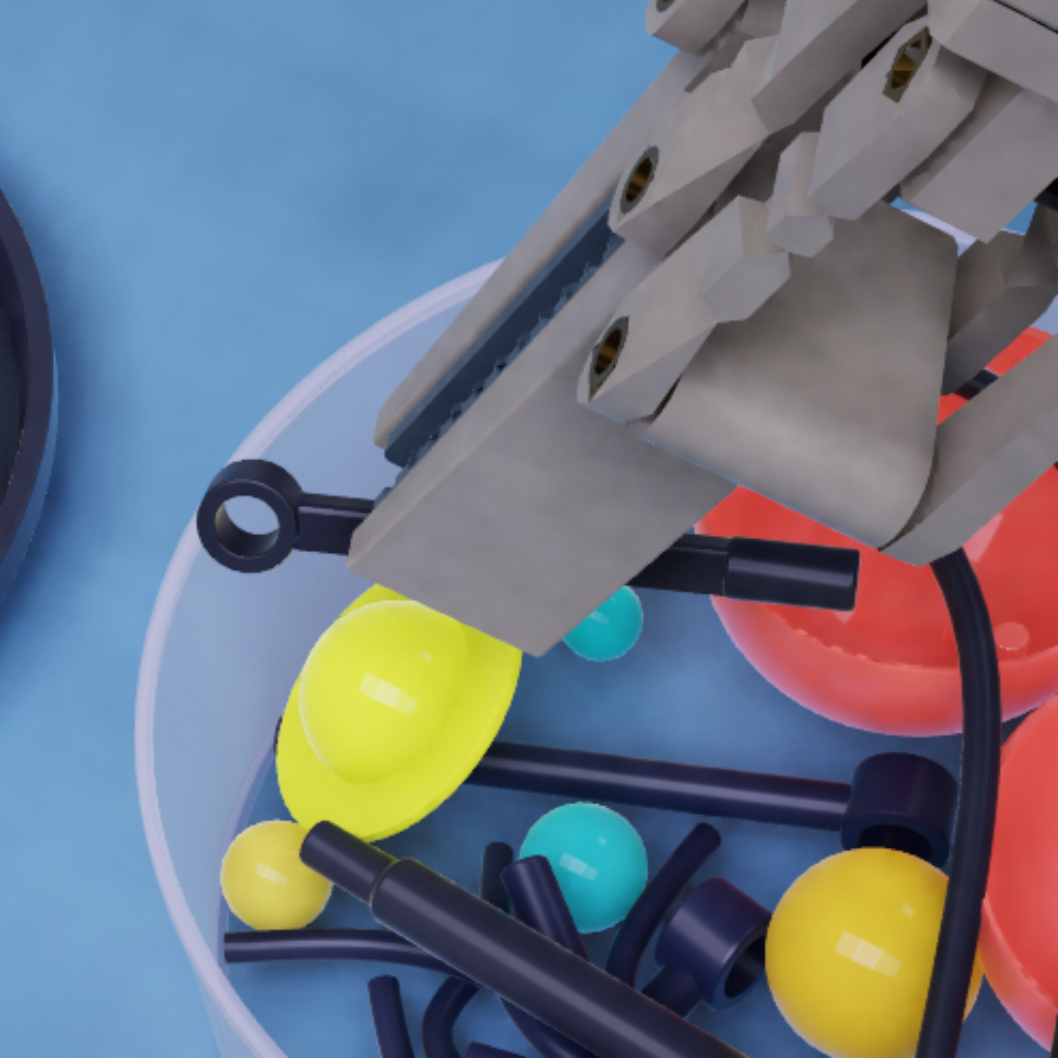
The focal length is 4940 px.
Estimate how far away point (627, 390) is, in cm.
38.0
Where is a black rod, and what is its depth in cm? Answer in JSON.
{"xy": [817, 576], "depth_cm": 44.6}
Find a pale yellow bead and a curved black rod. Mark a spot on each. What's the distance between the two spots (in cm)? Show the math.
Pale yellow bead: at (283, 896), depth ≈ 48.3 cm
Curved black rod: at (680, 873), depth ≈ 48.6 cm
Difference across the image ≈ 3.9 cm
Depth difference = 48.6 - 48.3 = 0.3 cm
Total distance = sqrt(difference across the image^2 + depth difference^2) = sqrt(3.9^2 + 0.3^2) = 3.9 cm
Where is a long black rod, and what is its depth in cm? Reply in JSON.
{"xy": [898, 813], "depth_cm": 48.2}
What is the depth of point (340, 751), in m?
0.48
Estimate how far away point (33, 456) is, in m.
0.52
